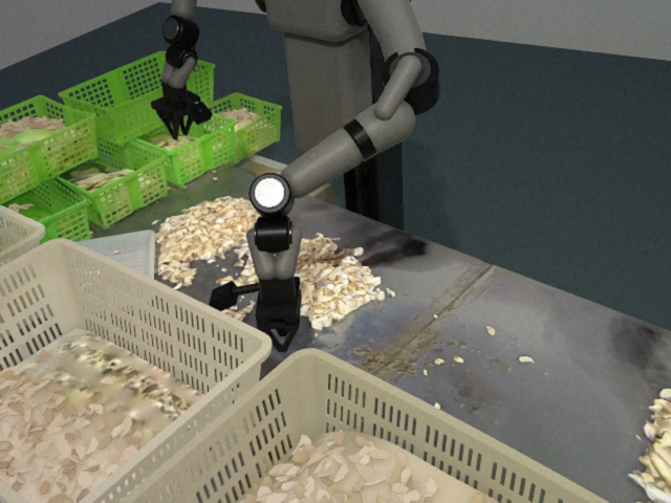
1. Work out how far the white crate at (x=71, y=312) is from the green basket at (x=206, y=138). A rough figure will do.
0.6 m
2. What depth does the camera see the white crate at (x=71, y=312) at? A rough figure will do.
1.4 m
3. ok so pixel (x=572, y=216) and the green basket at (x=206, y=138), which one is further away from the camera in this shot
pixel (x=572, y=216)
